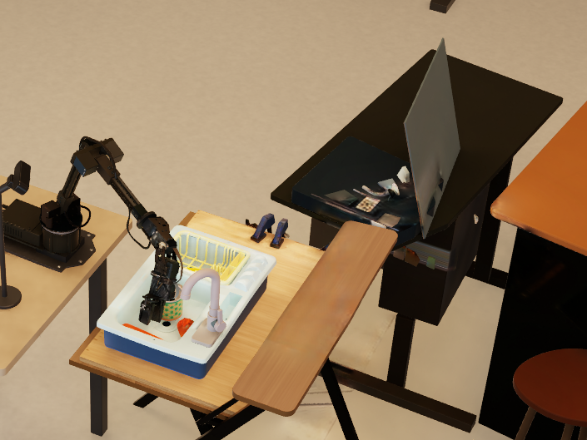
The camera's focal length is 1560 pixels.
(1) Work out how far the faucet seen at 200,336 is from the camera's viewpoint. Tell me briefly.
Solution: Close to 3.31 m.
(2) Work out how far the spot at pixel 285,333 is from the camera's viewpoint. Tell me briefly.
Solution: Close to 3.33 m.
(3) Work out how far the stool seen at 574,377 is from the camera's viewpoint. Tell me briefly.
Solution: Close to 3.87 m.
